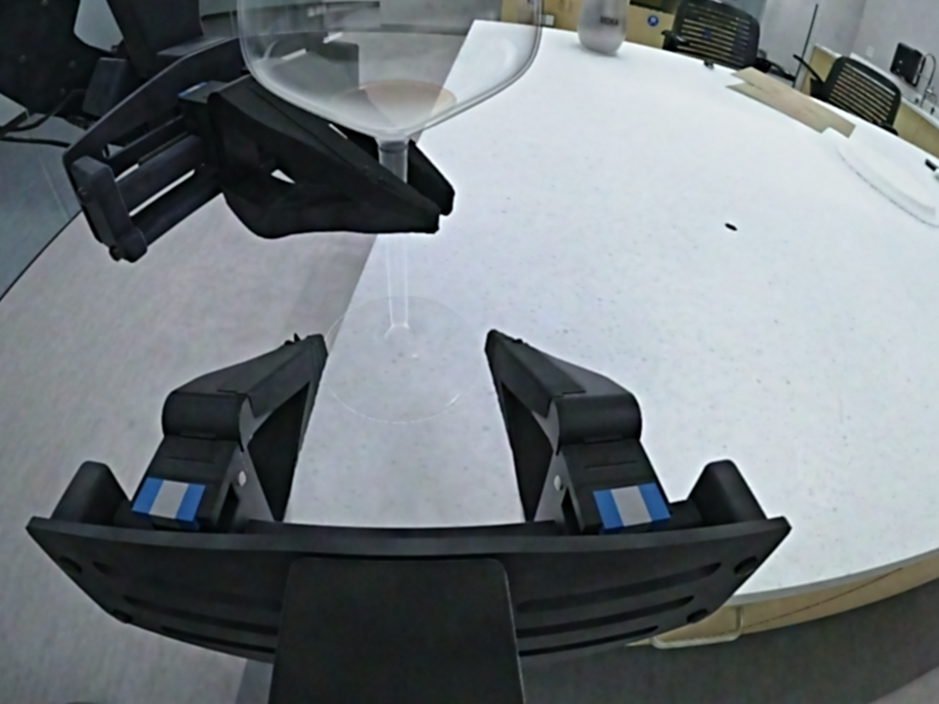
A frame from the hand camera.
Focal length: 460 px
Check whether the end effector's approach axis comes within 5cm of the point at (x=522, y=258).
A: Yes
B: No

B

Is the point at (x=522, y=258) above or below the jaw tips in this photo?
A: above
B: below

A

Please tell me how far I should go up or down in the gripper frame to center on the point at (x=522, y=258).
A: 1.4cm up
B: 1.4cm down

B

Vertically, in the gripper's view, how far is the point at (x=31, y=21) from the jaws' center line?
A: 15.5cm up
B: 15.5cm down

A

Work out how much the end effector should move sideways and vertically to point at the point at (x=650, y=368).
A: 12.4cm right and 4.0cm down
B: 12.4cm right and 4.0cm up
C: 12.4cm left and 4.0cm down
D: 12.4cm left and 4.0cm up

A

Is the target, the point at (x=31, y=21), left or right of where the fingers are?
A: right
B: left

B

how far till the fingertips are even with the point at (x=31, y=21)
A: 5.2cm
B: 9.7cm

A

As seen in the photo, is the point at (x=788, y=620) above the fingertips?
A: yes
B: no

B

